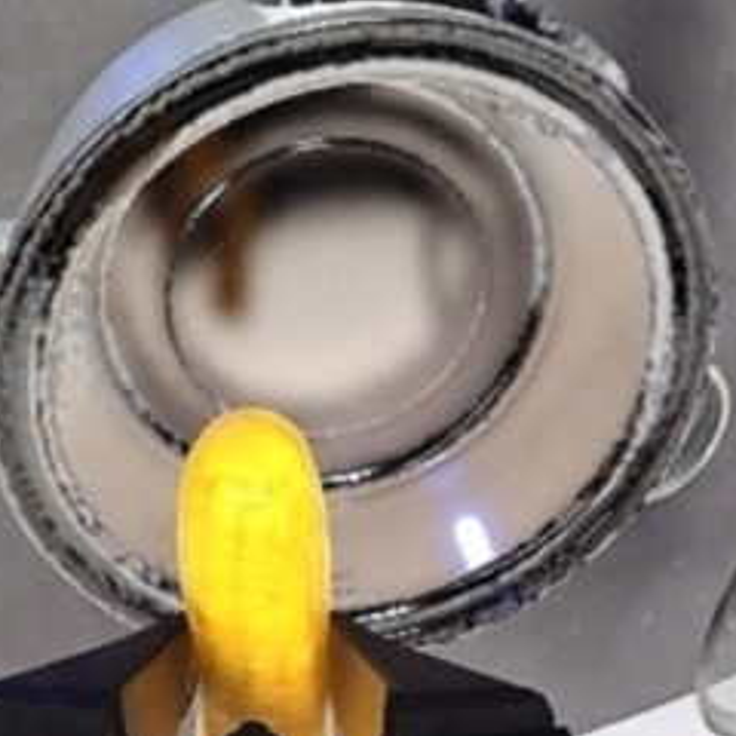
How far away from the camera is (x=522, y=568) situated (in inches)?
10.91

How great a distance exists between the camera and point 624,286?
0.244 meters

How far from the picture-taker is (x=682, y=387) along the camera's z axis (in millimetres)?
243

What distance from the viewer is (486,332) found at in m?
0.312

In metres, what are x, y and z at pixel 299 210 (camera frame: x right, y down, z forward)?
(-0.025, -0.058, 0.258)

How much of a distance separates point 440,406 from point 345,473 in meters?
0.055

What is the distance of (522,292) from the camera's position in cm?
30.6

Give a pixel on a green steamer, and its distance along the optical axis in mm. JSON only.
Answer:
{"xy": [243, 185], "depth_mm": 249}

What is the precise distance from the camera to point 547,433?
295mm

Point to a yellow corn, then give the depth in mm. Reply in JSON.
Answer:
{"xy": [280, 532], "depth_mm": 128}

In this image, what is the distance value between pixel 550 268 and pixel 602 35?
0.382 ft

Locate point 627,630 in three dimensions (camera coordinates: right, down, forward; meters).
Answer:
(0.230, 0.223, 0.568)

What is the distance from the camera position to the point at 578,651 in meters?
0.566

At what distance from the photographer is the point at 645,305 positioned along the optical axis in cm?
23.3

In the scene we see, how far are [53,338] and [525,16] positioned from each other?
6.13 inches
